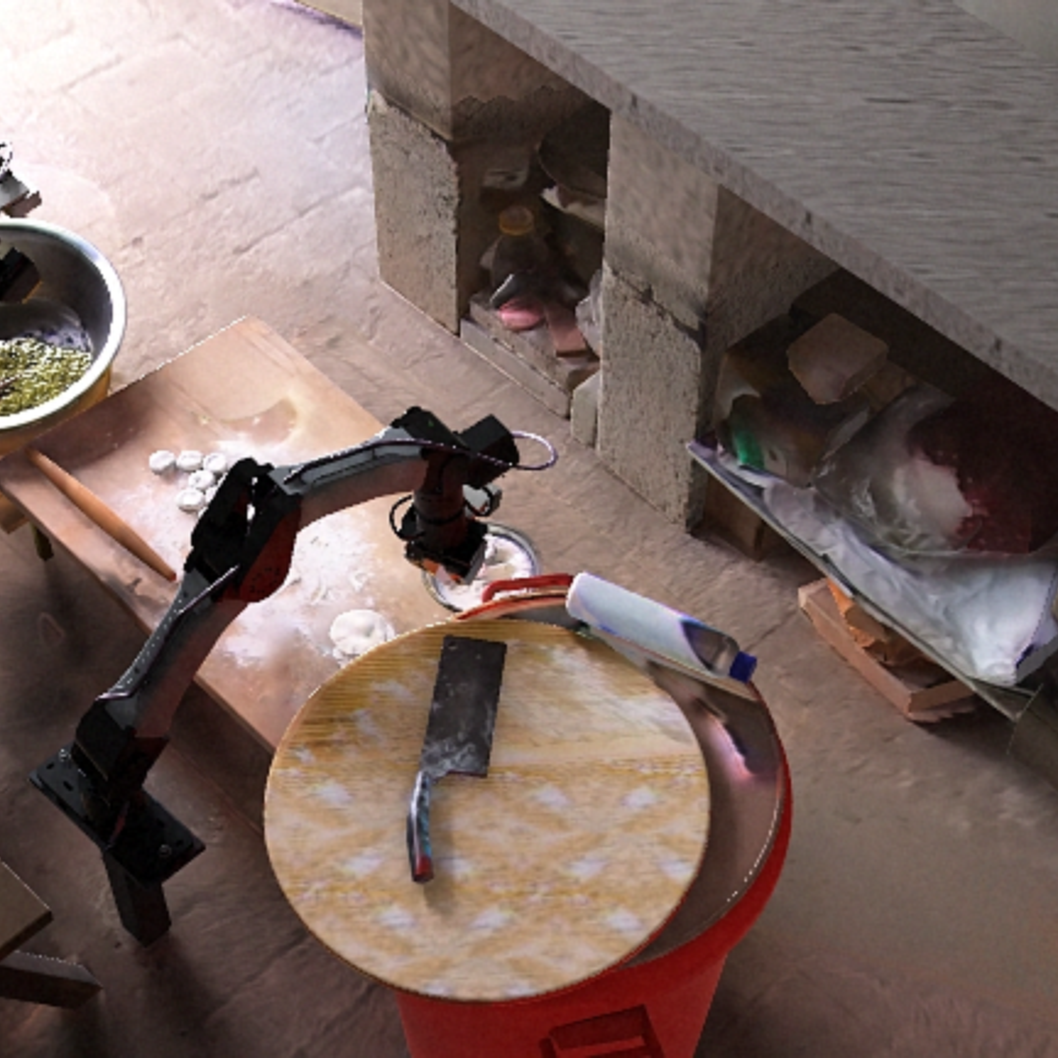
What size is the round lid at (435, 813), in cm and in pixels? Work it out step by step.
Real span ≈ 44.7 cm
Endpoints: (265, 813), (710, 813)
Span in pixels = 710 - 265 = 445 px
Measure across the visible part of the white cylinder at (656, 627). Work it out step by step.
Real span ≈ 19.5 cm
Endpoints: (570, 590), (733, 661)
Span in pixels = √((733 - 570)² + (661 - 590)²) = 178 px
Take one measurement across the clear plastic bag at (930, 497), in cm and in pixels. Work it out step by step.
Real span ≈ 21.3 cm
Endpoints: (866, 421), (969, 543)
Span in pixels = √((969 - 866)² + (543 - 421)²) = 160 px
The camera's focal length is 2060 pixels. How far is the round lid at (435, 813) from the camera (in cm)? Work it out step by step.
Distance from the camera = focal length × real span / span in pixels = 2060 × 44.7 / 445 = 206.9 cm
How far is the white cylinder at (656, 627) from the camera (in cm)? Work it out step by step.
Distance from the camera = focal length × real span / span in pixels = 2060 × 19.5 / 178 = 225.7 cm
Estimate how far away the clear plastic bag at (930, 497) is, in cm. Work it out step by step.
Distance from the camera = focal length × real span / span in pixels = 2060 × 21.3 / 160 = 274.2 cm
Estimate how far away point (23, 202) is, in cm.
233.3
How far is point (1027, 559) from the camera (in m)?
2.695
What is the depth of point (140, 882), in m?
2.268
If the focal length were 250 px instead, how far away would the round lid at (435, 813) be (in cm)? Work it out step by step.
Distance from the camera = focal length × real span / span in pixels = 250 × 44.7 / 445 = 25.1 cm
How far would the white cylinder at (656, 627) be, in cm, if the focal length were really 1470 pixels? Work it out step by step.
Distance from the camera = focal length × real span / span in pixels = 1470 × 19.5 / 178 = 161.0 cm
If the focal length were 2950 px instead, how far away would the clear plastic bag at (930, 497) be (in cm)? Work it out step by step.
Distance from the camera = focal length × real span / span in pixels = 2950 × 21.3 / 160 = 392.7 cm
